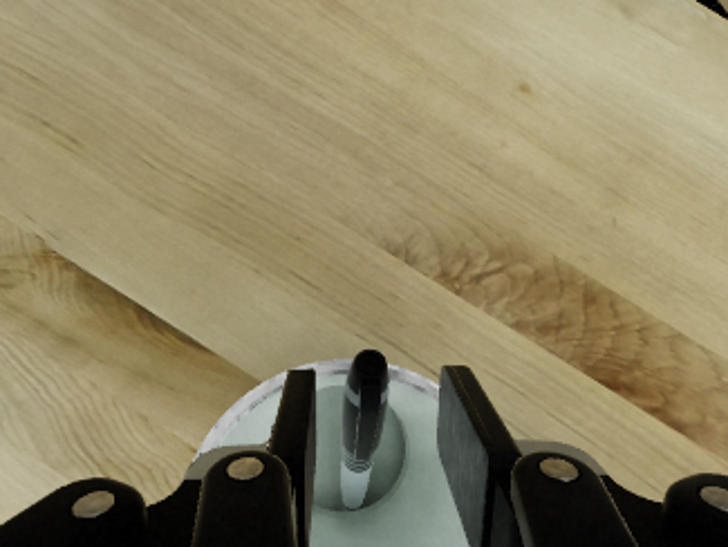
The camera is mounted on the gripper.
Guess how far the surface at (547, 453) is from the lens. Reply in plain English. It's about 73 mm away.
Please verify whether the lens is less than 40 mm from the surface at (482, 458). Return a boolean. False
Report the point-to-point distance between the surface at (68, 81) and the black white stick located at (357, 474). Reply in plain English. Roughly 231 mm in a straight line.
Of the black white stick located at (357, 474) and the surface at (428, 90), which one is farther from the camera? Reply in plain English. The surface at (428, 90) is further away.
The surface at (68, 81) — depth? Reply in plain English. Somewhere near 246 mm.
